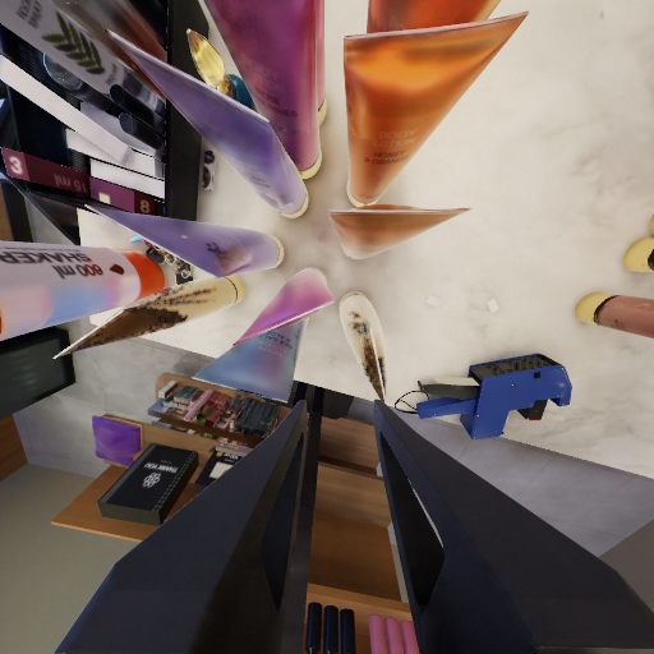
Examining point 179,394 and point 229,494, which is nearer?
point 229,494

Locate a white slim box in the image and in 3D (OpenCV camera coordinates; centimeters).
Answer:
(14, 79), at (-30.2, -23.9, 19.3)

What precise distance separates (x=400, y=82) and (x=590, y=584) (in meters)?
0.174

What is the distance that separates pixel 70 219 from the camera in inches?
20.30

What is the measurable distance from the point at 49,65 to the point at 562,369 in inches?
28.17

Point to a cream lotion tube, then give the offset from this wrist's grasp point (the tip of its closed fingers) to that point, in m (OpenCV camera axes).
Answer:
(363, 341), offset (0.020, -0.032, 0.043)

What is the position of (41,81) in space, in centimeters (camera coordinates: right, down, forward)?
(-30.7, -26.4, 21.4)

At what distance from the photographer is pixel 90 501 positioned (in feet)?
3.327

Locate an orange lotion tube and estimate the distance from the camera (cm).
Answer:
(403, 68), 9.5 cm

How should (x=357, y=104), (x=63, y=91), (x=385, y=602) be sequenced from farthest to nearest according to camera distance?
(x=385, y=602) → (x=63, y=91) → (x=357, y=104)

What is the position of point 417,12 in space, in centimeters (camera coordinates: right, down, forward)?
(4.7, -16.4, 10.4)

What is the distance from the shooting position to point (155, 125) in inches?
8.78

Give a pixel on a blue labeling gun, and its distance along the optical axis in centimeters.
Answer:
[530, 386], 30.5 centimeters

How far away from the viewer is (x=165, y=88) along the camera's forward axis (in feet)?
0.333

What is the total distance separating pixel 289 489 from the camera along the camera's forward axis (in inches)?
3.09

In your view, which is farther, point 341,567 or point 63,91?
point 341,567

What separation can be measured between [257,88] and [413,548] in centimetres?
26.0

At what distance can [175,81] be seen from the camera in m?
0.095

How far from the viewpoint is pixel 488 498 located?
0.139 feet

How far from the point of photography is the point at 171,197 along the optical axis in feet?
0.764

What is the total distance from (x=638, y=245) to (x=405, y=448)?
1.554 ft
